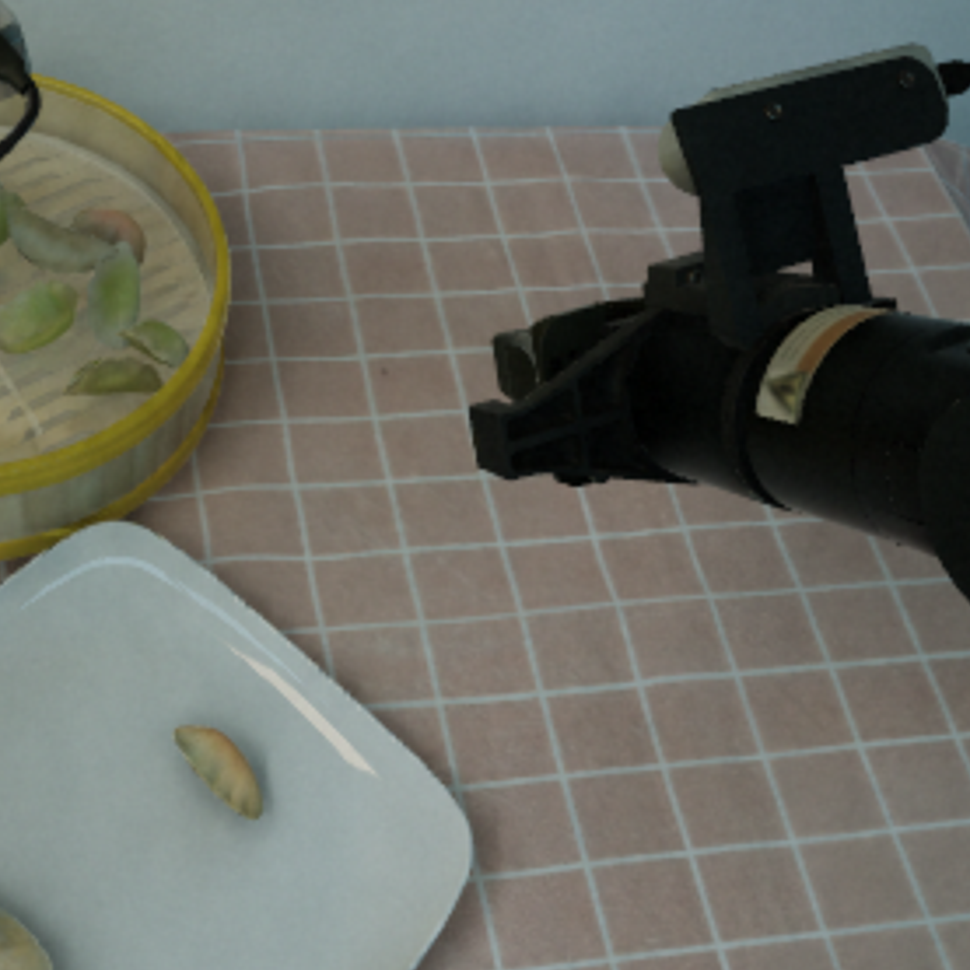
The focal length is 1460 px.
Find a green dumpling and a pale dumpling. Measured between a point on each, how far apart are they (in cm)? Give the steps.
Green dumpling: at (43, 309), depth: about 69.2 cm
Pale dumpling: at (232, 779), depth: about 59.7 cm
Difference in the image plane: about 21.9 cm
Depth difference = 69.2 - 59.7 = 9.5 cm
Straight-line distance = sqrt(difference in the image plane^2 + depth difference^2) = sqrt(21.9^2 + 9.5^2) = 23.9 cm
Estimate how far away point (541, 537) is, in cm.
70.9
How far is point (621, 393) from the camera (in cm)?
43.2
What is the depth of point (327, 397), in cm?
74.4
